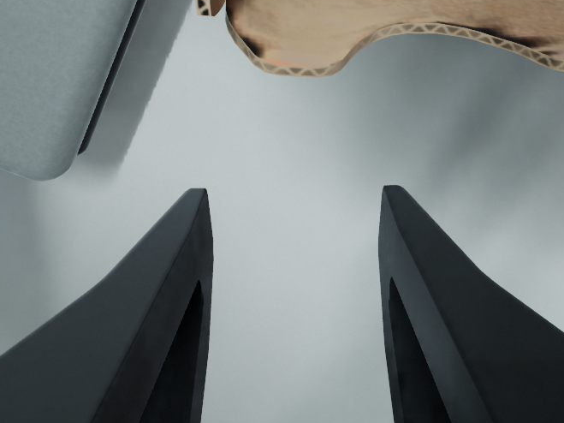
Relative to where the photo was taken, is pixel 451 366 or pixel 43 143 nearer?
pixel 451 366

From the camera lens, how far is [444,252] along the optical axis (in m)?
0.088

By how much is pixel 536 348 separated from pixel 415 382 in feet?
0.122

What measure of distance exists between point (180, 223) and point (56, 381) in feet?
0.122

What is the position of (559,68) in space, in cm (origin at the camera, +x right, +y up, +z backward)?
(6.4, 3.3, -16.2)

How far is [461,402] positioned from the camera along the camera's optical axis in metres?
0.068

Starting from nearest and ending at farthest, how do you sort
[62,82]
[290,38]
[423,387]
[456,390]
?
[456,390] → [423,387] → [290,38] → [62,82]

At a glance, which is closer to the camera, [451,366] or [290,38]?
[451,366]

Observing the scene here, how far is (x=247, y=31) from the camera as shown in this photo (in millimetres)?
174

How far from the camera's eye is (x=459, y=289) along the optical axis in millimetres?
79

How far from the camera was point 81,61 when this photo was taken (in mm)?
758

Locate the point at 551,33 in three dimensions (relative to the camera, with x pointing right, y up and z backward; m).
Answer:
(0.066, 0.044, -0.173)

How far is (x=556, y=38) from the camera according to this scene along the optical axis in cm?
17.1

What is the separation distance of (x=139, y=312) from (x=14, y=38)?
0.737 m

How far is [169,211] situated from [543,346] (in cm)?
5.6

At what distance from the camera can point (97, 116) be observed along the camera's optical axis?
0.913 metres

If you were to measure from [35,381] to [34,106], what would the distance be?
2.544 ft

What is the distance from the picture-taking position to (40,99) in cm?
78.5

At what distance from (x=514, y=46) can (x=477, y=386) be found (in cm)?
12.6

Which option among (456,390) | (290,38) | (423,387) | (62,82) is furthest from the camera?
(62,82)

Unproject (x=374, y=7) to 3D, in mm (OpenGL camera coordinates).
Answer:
(24, 52, -182)

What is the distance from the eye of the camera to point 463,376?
67mm

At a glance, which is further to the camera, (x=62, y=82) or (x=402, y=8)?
(x=62, y=82)
